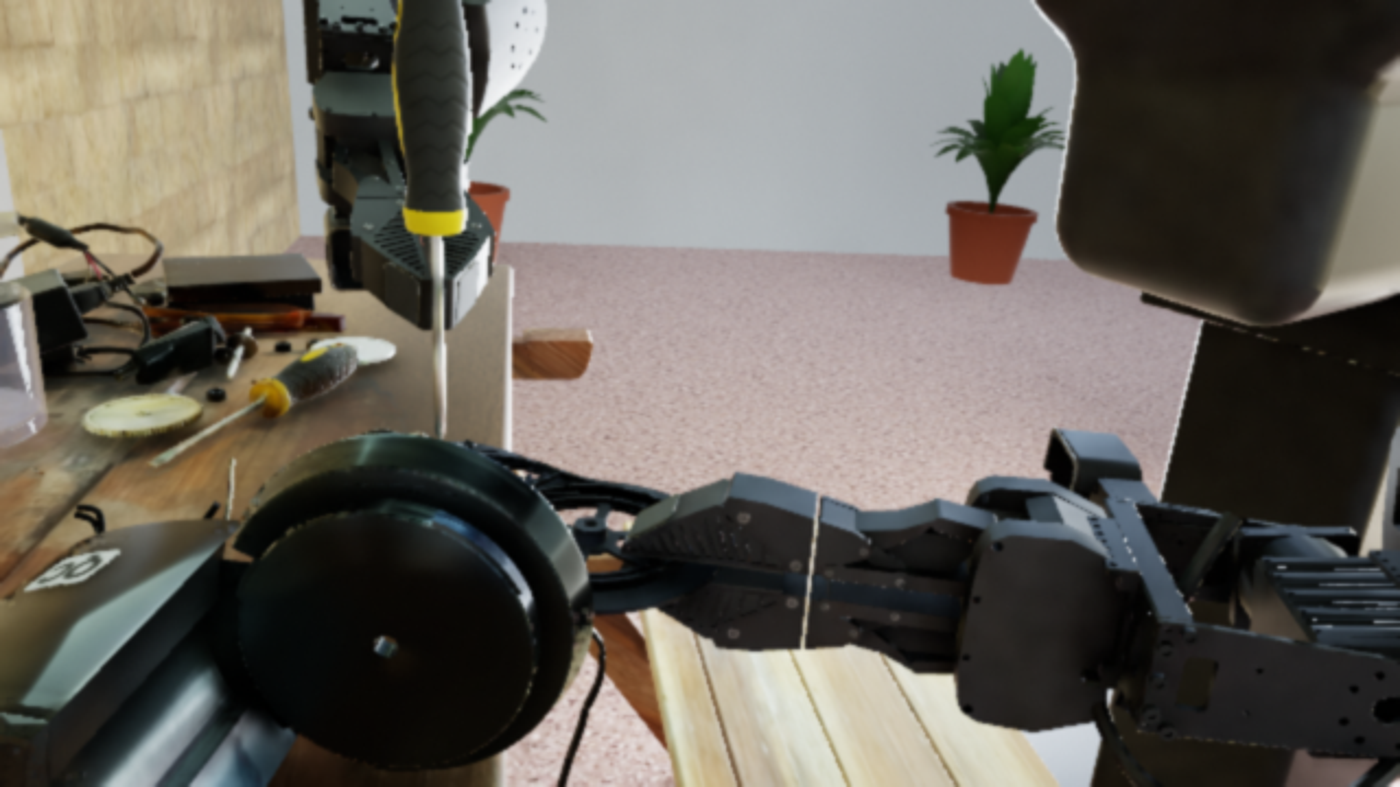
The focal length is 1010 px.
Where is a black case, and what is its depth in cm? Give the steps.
Location: (213, 287)
Edge pixels: (153, 278), (321, 282)
Span in pixels = √((321 - 153)² + (282 - 278)²) = 168 px
Physical span ≈ 14.9 cm
Depth = focal length · physical span / span in pixels = 1010 · 14.9 / 168 = 89.6 cm
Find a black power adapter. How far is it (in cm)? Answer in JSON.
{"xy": [62, 318], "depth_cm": 70.1}
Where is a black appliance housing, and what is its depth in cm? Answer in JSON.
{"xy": [95, 691], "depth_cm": 27.2}
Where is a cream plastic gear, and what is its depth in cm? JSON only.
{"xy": [127, 420], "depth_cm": 63.5}
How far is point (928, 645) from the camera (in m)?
0.40
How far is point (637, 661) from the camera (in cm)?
138.4
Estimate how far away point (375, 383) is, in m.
0.76
